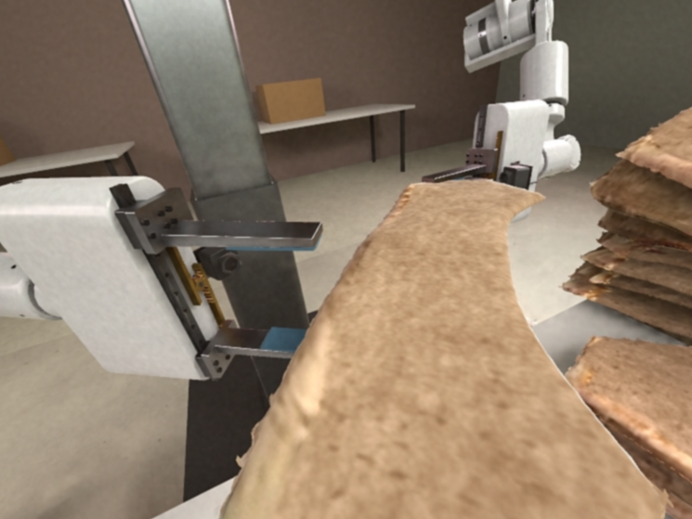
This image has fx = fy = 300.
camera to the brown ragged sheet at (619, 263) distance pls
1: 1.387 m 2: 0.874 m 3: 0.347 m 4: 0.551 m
3
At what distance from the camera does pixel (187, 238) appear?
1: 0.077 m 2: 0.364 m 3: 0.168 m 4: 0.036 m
3
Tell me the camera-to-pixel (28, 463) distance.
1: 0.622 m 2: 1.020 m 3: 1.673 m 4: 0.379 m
2
